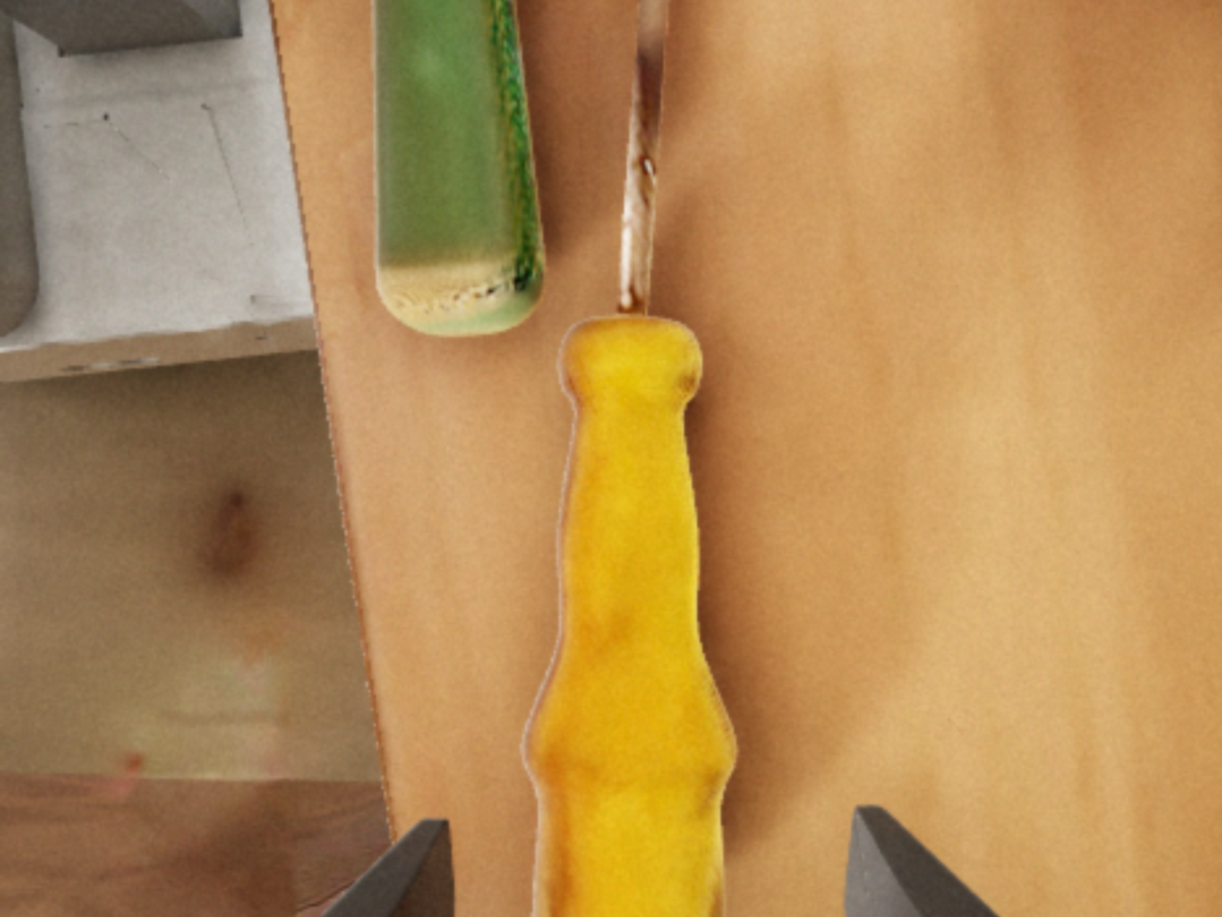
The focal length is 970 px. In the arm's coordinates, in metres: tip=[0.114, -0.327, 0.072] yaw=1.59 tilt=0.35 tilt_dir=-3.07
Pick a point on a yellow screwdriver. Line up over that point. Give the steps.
Yellow screwdriver: at (630, 816)
Going straight down, the gripper lands at: (651, 830)
Gap right in the image ≈ -0.003 m
Gap up in the image ≈ 0.002 m
Image right, in the arm's axes = (cos(yaw), sin(yaw)) = (cos(1.59), sin(1.59)) = (-0.019, 1.000)
Image up, in the arm's axes = (-sin(yaw), cos(yaw)) = (-1.000, -0.019)
Move = gap right * image right + gap up * image up = -0.003 * (-0.019, 1.000) + 0.002 * (-1.000, -0.019) = (-0.002, -0.003) m
Target = tip + move = (0.114, -0.327) + (-0.002, -0.003) = (0.112, -0.330) m
Distance to move = sqrt((-0.002)^2 + (-0.003)^2) = 0.004 m
Already lined up (within 0.02 m)? 0.004 < 0.02, so yes
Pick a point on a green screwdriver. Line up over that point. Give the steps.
Green screwdriver: at (432, 194)
Going straight down, the gripper lands at: (651, 830)
Gap right in the image ≈ -0.028 m
Gap up in the image ≈ 0.075 m
Image right, in the arm's axes = (cos(yaw), sin(yaw)) = (cos(1.59), sin(1.59)) = (-0.019, 1.000)
Image up, in the arm's axes = (-sin(yaw), cos(yaw)) = (-1.000, -0.019)
Move = gap right * image right + gap up * image up = -0.028 * (-0.019, 1.000) + 0.075 * (-1.000, -0.019) = (-0.074, -0.029) m
Target = tip + move = (0.114, -0.327) + (-0.074, -0.029) = (0.040, -0.356) m
Distance to move = sqrt((-0.074)^2 + (-0.029)^2) = 0.079 m
Already lined up (within 0.02 m)? 0.079 >= 0.02, so no
